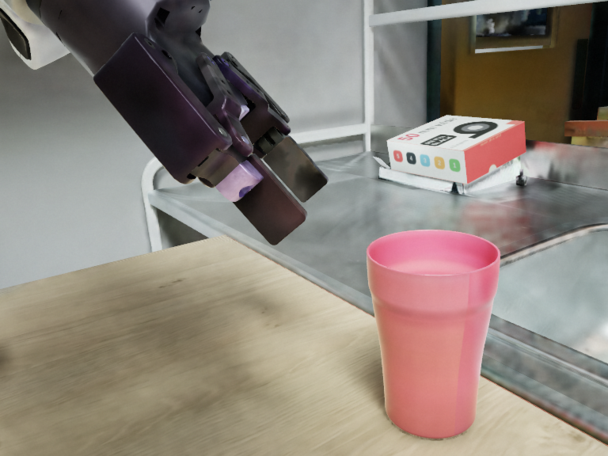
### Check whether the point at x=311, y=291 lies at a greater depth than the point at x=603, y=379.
Yep

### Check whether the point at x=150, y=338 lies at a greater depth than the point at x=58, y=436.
Yep

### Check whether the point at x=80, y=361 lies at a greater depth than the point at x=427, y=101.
Nope

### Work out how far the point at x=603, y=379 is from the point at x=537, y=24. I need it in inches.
65.7in

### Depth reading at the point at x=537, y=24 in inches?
68.6in

